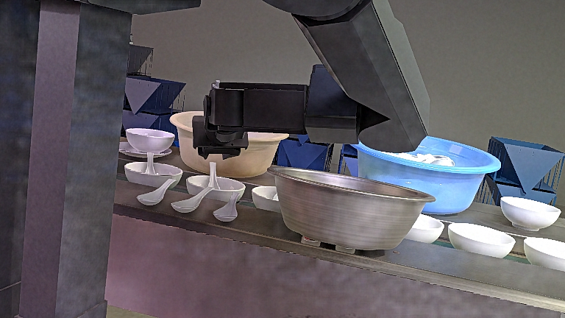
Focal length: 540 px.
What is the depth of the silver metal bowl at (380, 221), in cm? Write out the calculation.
True span ≈ 20.0 cm
Edges: (278, 197), (413, 224)
Apparent span = √((413 - 278)² + (224 - 197)²) = 138 px
Distance = focal length · true span / apparent span = 540 · 20.0 / 138 = 78.3 cm
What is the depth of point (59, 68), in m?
0.449
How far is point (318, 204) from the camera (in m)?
0.740
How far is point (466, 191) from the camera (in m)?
1.112
